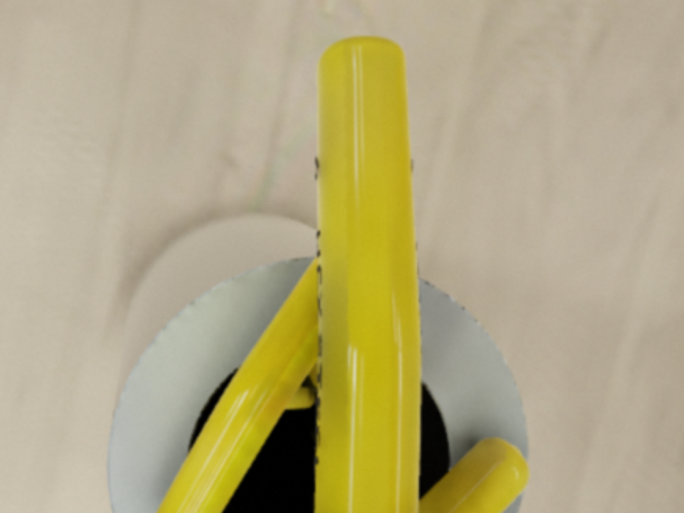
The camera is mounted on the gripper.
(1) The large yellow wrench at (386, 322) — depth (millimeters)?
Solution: ~169 mm
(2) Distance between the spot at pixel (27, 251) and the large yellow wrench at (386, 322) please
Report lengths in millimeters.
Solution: ~221 mm
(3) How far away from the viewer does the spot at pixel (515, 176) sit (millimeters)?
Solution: ~383 mm
